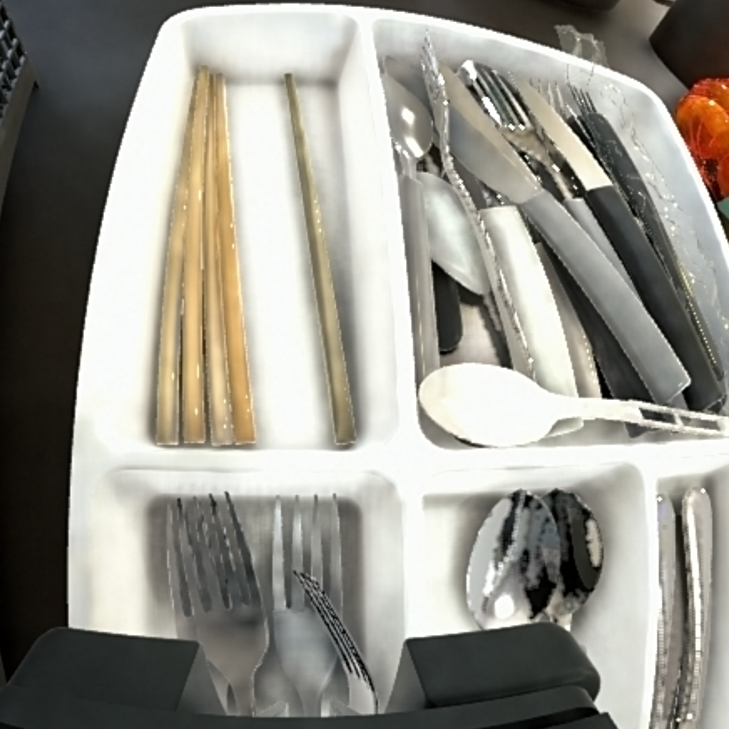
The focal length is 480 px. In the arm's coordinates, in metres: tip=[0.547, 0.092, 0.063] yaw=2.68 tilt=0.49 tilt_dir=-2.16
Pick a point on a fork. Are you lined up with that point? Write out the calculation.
Fork: pixel (306, 634)
Spot straight below the gripper: (306, 698)
Error right in the picture ≈ 0.000 m
Error up in the picture ≈ 0.024 m
Picture right, in the arm's axes = (cos(yaw), sin(yaw)) = (cos(2.68), sin(2.68)) = (-0.895, 0.445)
Picture up, in the arm's axes = (-sin(yaw), cos(yaw)) = (-0.445, -0.895)
Move = error right · picture right + error up · picture up = 0.000 · (-0.895, 0.445) + 0.024 · (-0.445, -0.895) = (-0.011, -0.021) m
Target = tip + move = (0.547, 0.092) + (-0.011, -0.021) = (0.536, 0.071) m
Distance to move = √((-0.011)² + (-0.021)²) = 0.024 m
Lined up (within 0.02 m)? 0.024 ≥ 0.02, so no
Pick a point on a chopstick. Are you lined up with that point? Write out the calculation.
Chopstick: pixel (340, 387)
Spot straight below the gripper: (306, 698)
Error right in the picture ≈ 0.014 m
Error up in the picture ≈ 0.112 m
Picture right, in the arm's axes = (cos(yaw), sin(yaw)) = (cos(2.68), sin(2.68)) = (-0.895, 0.445)
Picture up, in the arm's axes = (-sin(yaw), cos(yaw)) = (-0.445, -0.895)
Move = error right · picture right + error up · picture up = 0.014 · (-0.895, 0.445) + 0.112 · (-0.445, -0.895) = (-0.062, -0.094) m
Target = tip + move = (0.547, 0.092) + (-0.062, -0.094) = (0.485, -0.002) m
Distance to move = √((-0.062)² + (-0.094)²) = 0.113 m
Lined up (within 0.02 m)? 0.113 ≥ 0.02, so no
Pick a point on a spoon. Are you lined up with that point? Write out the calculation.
Spoon: pixel (520, 589)
Spot straight below the gripper: (306, 698)
Error right in the picture ≈ 0.083 m
Error up in the picture ≈ 0.033 m
Picture right, in the arm's axes = (cos(yaw), sin(yaw)) = (cos(2.68), sin(2.68)) = (-0.895, 0.445)
Picture up, in the arm's axes = (-sin(yaw), cos(yaw)) = (-0.445, -0.895)
Move = error right · picture right + error up · picture up = 0.083 · (-0.895, 0.445) + 0.033 · (-0.445, -0.895) = (-0.089, 0.007) m
Target = tip + move = (0.547, 0.092) + (-0.089, 0.007) = (0.458, 0.099) m
Distance to move = √((-0.089)² + 0.007²) = 0.089 m
Lined up (within 0.02 m)? 0.089 ≥ 0.02, so no
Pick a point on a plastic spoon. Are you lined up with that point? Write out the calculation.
Plastic spoon: pixel (512, 403)
Spot straight below the gripper: (306, 698)
Error right in the picture ≈ 0.073 m
Error up in the picture ≈ 0.101 m
Picture right, in the arm's axes = (cos(yaw), sin(yaw)) = (cos(2.68), sin(2.68)) = (-0.895, 0.445)
Picture up, in the arm's axes = (-sin(yaw), cos(yaw)) = (-0.445, -0.895)
Move = error right · picture right + error up · picture up = 0.073 · (-0.895, 0.445) + 0.101 · (-0.445, -0.895) = (-0.110, -0.058) m
Target = tip + move = (0.547, 0.092) + (-0.110, -0.058) = (0.437, 0.034) m
Distance to move = √((-0.110)² + (-0.058)²) = 0.124 m
Lined up (within 0.02 m)? 0.124 ≥ 0.02, so no
